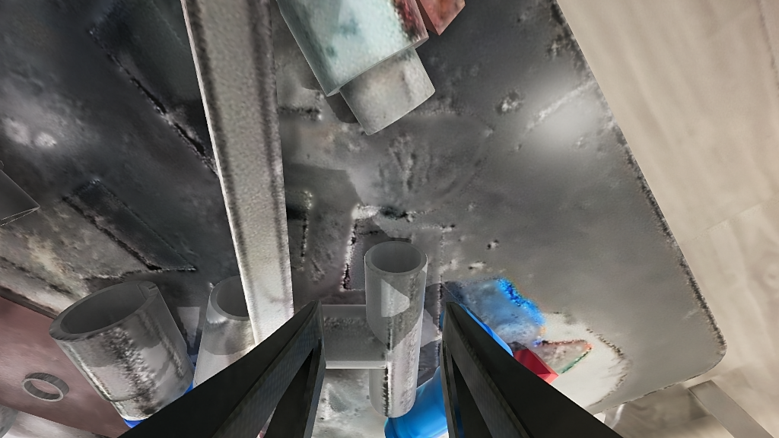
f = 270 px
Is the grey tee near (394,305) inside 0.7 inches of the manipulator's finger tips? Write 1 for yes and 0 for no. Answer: 1
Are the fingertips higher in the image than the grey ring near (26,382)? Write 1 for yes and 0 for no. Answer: 1.
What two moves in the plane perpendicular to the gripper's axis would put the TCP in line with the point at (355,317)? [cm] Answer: Shift 1.1 centimetres to the left and 1.5 centimetres down.
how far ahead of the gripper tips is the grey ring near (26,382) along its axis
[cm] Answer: 2.9 centimetres or so.
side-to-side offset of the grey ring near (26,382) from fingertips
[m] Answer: It comes to 0.201 metres to the left.
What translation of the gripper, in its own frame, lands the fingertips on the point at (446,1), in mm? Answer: In gripper coordinates, the offset from the fingertips to the point at (446,1) is 18 millimetres to the right, 92 millimetres up and 21 millimetres forward.
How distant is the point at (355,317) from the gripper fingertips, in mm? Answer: 25 millimetres in a straight line.
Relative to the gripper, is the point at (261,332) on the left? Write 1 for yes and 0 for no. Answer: 1
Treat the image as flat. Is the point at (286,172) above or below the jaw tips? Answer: The point at (286,172) appears above the jaw tips in the image.
